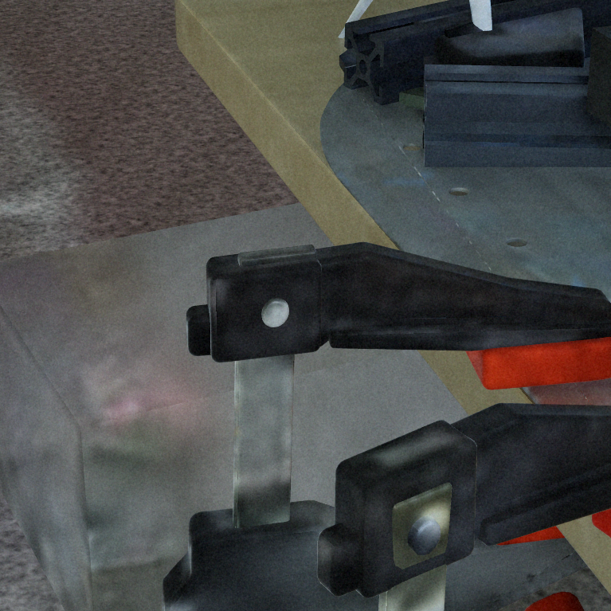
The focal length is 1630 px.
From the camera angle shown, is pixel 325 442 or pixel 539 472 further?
pixel 325 442

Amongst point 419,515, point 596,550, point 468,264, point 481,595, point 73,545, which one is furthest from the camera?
point 73,545

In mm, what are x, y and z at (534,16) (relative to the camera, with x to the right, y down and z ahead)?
(84, -105, 592)

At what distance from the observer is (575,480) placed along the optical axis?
1.068ft

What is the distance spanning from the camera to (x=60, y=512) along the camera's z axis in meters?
1.394

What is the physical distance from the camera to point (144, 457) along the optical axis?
51.48 inches

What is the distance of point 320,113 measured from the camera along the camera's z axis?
565 mm

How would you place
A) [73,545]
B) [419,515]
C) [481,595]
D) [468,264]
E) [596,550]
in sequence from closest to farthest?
[419,515], [596,550], [481,595], [468,264], [73,545]

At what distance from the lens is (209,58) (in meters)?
0.650

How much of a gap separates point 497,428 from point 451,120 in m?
0.218

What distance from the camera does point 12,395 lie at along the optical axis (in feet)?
4.875

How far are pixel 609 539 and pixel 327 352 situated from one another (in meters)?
1.015

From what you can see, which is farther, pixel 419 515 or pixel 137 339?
pixel 137 339

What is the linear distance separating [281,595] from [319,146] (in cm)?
17.3

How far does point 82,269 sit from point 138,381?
0.222 metres

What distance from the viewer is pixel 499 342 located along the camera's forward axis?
1.273ft

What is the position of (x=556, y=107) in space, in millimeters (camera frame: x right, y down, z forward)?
(79, -62, 509)

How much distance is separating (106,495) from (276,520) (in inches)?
35.87

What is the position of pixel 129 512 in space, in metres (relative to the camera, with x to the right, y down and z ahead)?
(-0.143, 0.169, 1.324)

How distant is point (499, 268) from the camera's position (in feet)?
1.490

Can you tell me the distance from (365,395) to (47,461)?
281 mm

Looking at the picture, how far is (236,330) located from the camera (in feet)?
1.244

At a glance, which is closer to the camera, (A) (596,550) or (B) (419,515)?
(B) (419,515)
